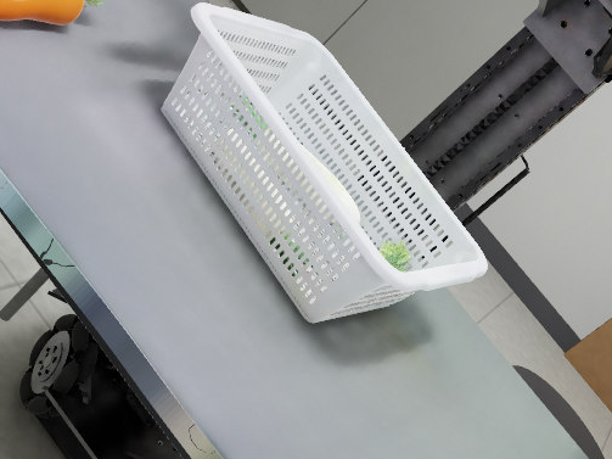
Of the point at <525, 402> and the point at <100, 117>, which one is farther from the camera? The point at <525, 402>
I need to know: is the white plastic basket near <366, 285> over 200 cm from the camera? Yes or no? No
Calculate the distance from the white plastic basket near <366, 285> to the point at <525, 402>. Round it. 39 cm
Depth-wise, the point at <146, 449> or the point at <213, 301>: which comes first? The point at <213, 301>
Say how far the point at <161, 320> is from the point at <271, 323>. Round it. 14 cm
In three-dimensional space, how far apart are the point at <213, 301> and the point at <37, 54>? Round it. 28 cm
